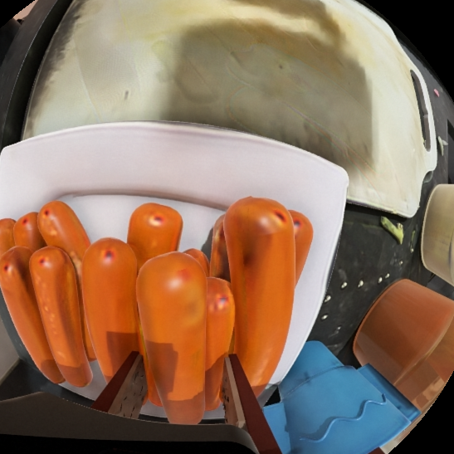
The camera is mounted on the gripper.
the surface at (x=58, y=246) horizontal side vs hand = left
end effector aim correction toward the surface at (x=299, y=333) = 7.3 cm right; 0.0 cm up
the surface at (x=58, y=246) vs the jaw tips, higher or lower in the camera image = higher
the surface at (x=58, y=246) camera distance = 8.9 cm
